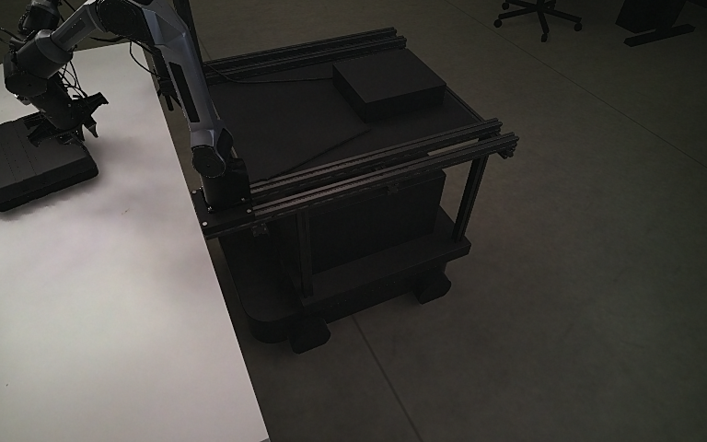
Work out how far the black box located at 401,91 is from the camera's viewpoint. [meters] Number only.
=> 1.28
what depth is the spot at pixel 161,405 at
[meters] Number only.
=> 0.71
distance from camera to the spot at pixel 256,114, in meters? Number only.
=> 1.31
